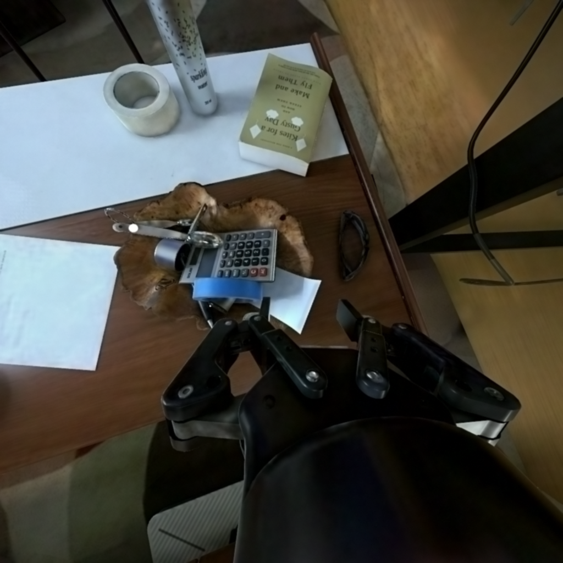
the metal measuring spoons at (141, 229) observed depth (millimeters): 246
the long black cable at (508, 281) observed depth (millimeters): 246
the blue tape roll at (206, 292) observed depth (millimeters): 205
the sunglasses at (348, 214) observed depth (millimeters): 314
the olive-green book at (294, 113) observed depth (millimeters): 323
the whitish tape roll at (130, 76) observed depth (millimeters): 314
